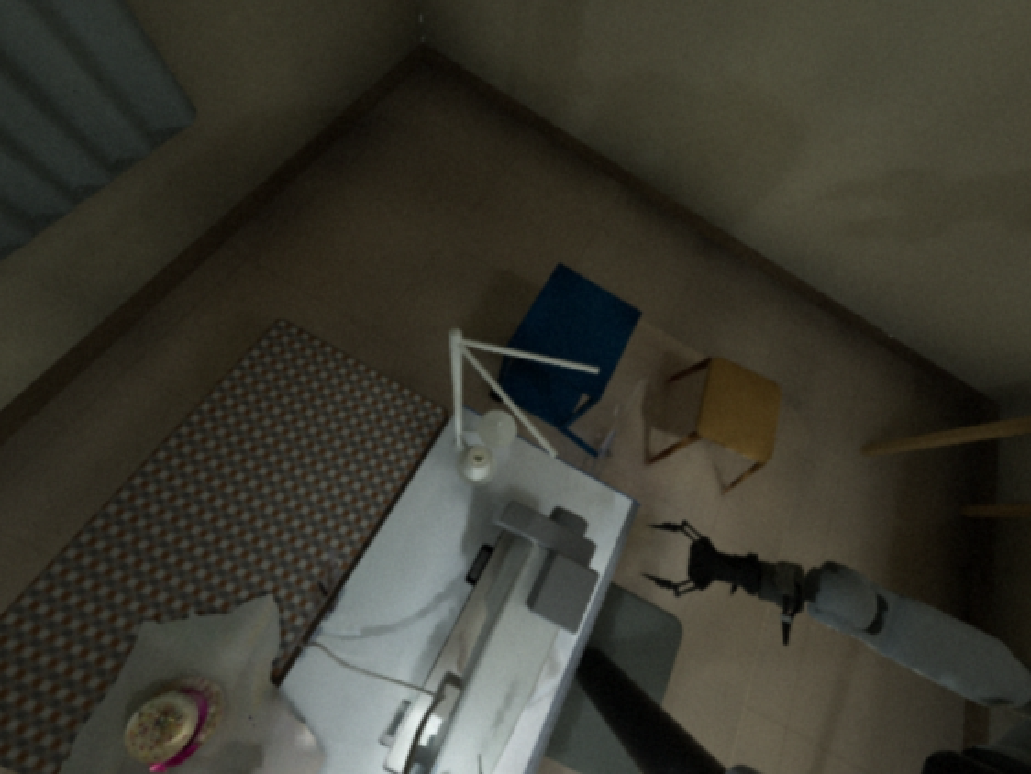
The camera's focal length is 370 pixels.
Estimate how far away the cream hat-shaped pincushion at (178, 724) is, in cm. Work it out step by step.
Physical span ≈ 11.7 cm
Edge pixels: (151, 697), (201, 747)
Apparent span = √((201 - 151)² + (747 - 697)²) = 71 px
Depth = focal length · physical span / apparent span = 370 · 11.7 / 71 = 61.0 cm
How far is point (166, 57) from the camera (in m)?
1.172
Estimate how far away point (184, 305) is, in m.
1.546
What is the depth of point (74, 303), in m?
1.280
